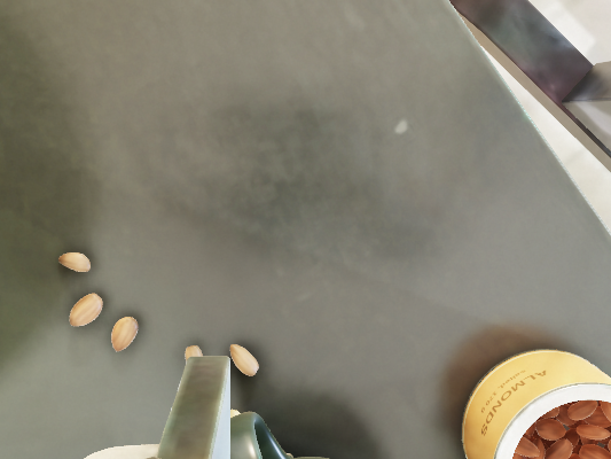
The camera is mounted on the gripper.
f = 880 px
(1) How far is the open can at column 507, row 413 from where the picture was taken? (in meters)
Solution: Close to 0.399 m.
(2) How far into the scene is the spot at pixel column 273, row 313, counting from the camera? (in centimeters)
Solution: Somewhere near 43.9 cm.
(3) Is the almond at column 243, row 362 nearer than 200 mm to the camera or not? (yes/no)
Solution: No.
